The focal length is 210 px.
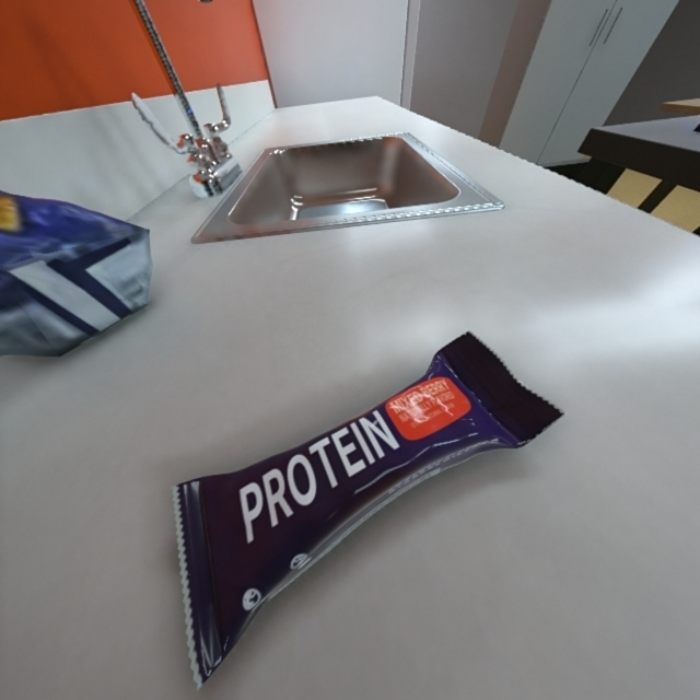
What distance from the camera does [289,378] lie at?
12.3cm

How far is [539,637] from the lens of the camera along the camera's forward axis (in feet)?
0.21

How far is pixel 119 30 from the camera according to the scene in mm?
328

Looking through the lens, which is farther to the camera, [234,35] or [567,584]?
[234,35]

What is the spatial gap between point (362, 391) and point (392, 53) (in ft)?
6.02

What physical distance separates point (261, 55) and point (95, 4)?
126.3 cm

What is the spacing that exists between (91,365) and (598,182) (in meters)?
0.71

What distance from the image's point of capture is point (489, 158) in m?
0.34

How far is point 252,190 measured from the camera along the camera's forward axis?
35.4cm

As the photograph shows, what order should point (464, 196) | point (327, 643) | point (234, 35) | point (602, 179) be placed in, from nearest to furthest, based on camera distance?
point (327, 643)
point (464, 196)
point (602, 179)
point (234, 35)

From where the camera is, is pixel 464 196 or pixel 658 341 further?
pixel 464 196

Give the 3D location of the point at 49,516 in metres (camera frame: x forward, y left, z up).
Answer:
(0.091, 0.131, -0.073)

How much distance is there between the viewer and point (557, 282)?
15.4 centimetres

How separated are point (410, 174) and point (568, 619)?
0.57 m

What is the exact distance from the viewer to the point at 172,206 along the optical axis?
32.3cm

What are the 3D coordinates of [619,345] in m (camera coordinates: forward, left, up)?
(0.120, -0.154, 0.003)

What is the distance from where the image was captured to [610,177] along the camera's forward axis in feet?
1.17
